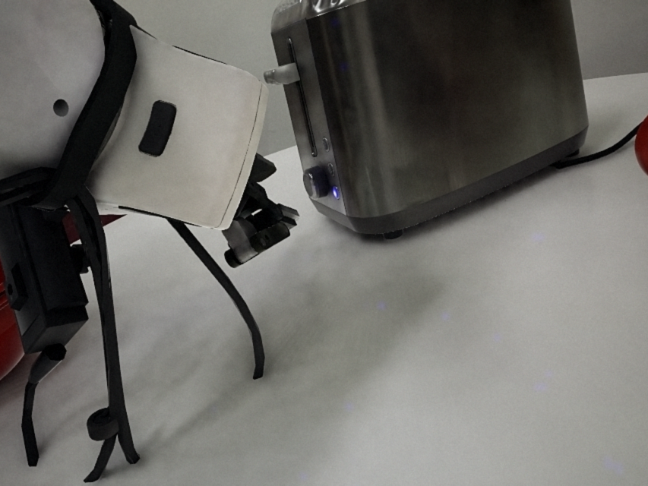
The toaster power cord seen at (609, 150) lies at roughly 0.41 metres from the camera.
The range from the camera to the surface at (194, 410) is 0.26 metres.
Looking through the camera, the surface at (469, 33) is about 0.34 metres away.
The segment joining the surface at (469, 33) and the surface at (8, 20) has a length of 0.29 metres.
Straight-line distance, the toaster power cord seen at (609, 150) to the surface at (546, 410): 0.30 metres.
